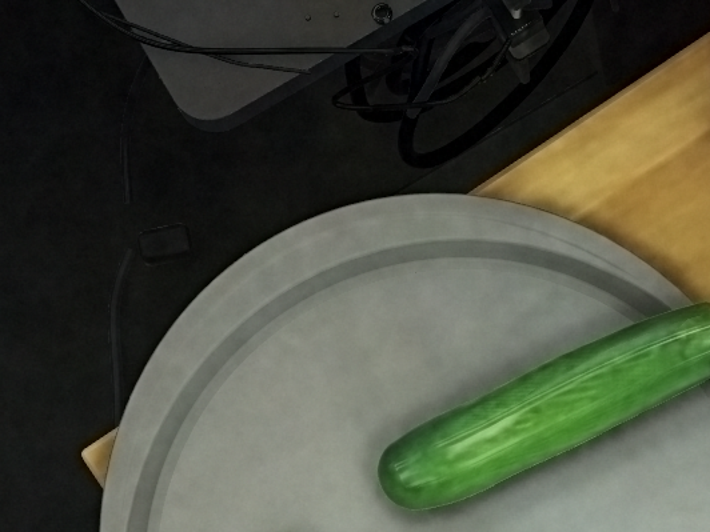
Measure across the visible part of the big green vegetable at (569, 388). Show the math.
Real span ≈ 4.1 cm
Edge pixels: (554, 357), (593, 437)
Apparent span = √((593 - 554)² + (437 - 357)²) = 89 px
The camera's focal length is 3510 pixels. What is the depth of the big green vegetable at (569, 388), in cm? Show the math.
Distance from the camera = focal length · real span / apparent span = 3510 · 4.1 / 89 = 161.7 cm
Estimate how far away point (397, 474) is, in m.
1.610
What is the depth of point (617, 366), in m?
1.610
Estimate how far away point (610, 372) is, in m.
1.611
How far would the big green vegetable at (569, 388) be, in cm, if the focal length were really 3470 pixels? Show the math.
Distance from the camera = focal length · real span / apparent span = 3470 · 4.1 / 89 = 159.9 cm
